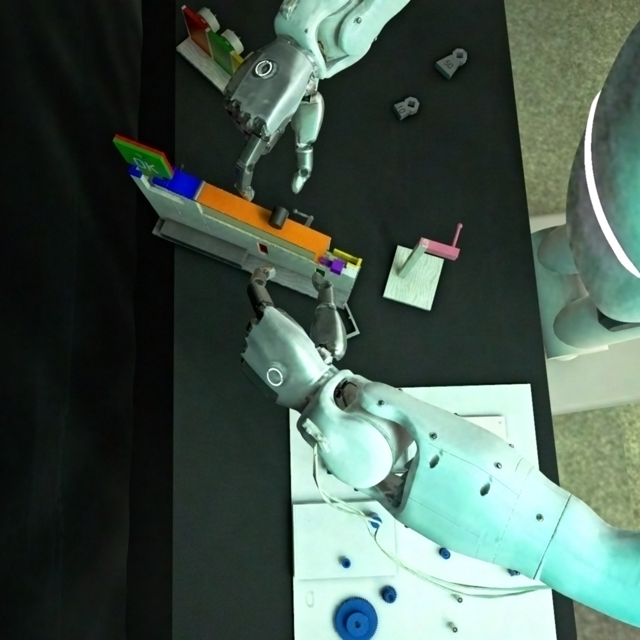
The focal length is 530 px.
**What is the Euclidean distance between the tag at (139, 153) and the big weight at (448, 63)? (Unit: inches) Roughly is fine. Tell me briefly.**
Around 23 inches, point to point.

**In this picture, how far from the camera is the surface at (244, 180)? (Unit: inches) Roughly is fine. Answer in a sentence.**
It's about 25 inches away.

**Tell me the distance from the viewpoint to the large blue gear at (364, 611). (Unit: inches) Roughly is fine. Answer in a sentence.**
It's 30 inches away.

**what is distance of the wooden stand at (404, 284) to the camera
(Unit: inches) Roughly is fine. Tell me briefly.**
About 34 inches from the camera.

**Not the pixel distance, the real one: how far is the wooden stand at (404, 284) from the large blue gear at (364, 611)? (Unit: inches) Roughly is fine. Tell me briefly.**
Around 19 inches, point to point.

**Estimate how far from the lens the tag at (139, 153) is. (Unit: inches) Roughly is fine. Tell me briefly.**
Depth: 26 inches.

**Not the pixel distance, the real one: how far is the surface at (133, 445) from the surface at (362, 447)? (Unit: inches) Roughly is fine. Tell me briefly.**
47 inches or so.

